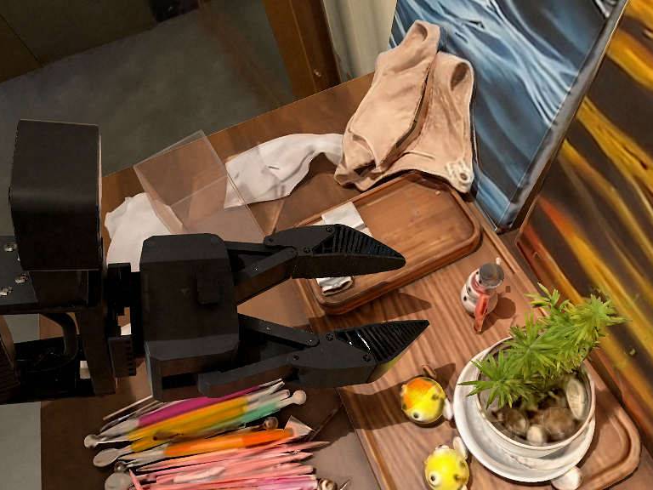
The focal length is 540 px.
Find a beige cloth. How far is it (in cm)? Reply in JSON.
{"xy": [435, 111], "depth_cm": 50.2}
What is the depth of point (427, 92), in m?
0.506
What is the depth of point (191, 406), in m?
0.429
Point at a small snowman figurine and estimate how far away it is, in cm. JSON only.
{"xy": [479, 301], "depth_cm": 40.0}
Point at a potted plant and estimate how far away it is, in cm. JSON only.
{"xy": [533, 384], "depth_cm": 34.8}
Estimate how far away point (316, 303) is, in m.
0.466
